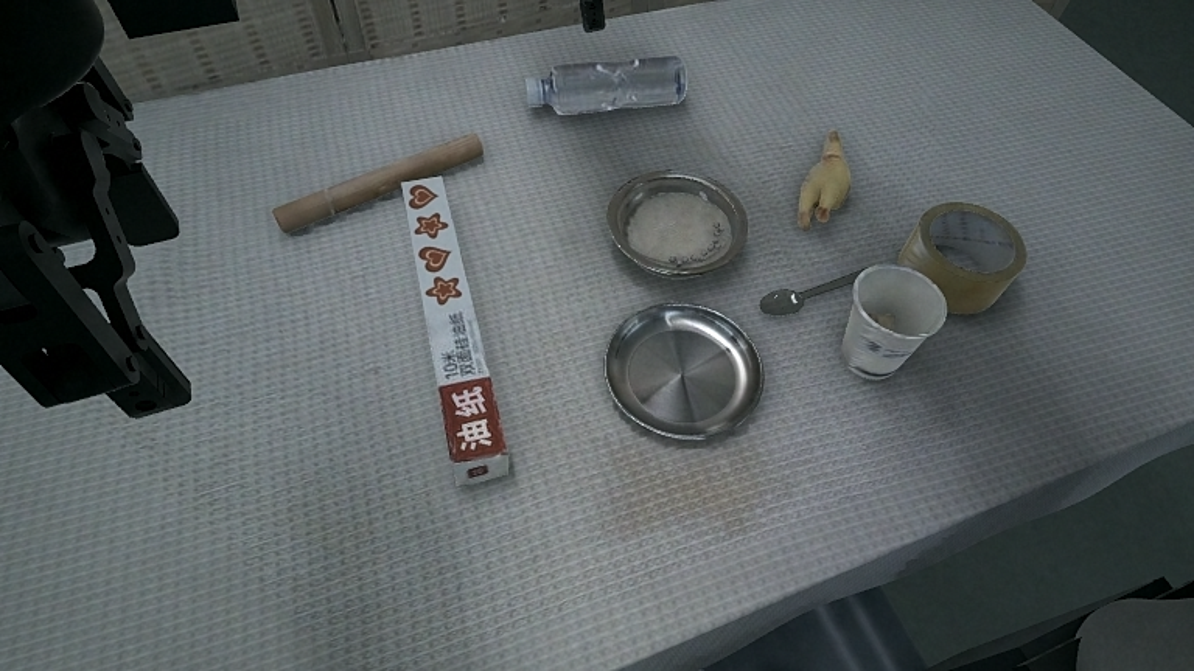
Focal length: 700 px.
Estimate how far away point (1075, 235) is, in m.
0.730
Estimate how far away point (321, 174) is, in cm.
75.0
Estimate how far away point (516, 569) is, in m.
0.525
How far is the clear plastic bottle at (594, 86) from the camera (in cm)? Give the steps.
Actual size ≈ 16.5 cm
Opposite edges: (542, 91), (687, 78)
Size in pixels = √((687 − 542)² + (91 − 78)²) = 146 px
Depth = focal length × actual size ÷ size in pixels = 700 × 16.5 ÷ 146 = 79.1 cm
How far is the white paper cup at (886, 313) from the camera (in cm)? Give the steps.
Actual size ≈ 10.0 cm
Opposite edges: (841, 356), (926, 276)
Size in pixels = √((926 − 841)² + (356 − 276)²) = 117 px
Depth = focal length × actual size ÷ size in pixels = 700 × 10.0 ÷ 117 = 59.8 cm
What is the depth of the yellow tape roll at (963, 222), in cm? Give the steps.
Actual size ≈ 10.1 cm
Opposite edges: (920, 217), (1005, 290)
Size in pixels = √((1005 − 920)² + (290 − 217)²) = 112 px
Depth = focal length × actual size ÷ size in pixels = 700 × 10.1 ÷ 112 = 63.1 cm
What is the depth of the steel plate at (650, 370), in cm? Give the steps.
Actual size ≈ 14.2 cm
Opposite edges: (603, 370), (763, 370)
Size in pixels = 763 − 603 = 160 px
Depth = focal length × actual size ÷ size in pixels = 700 × 14.2 ÷ 160 = 62.1 cm
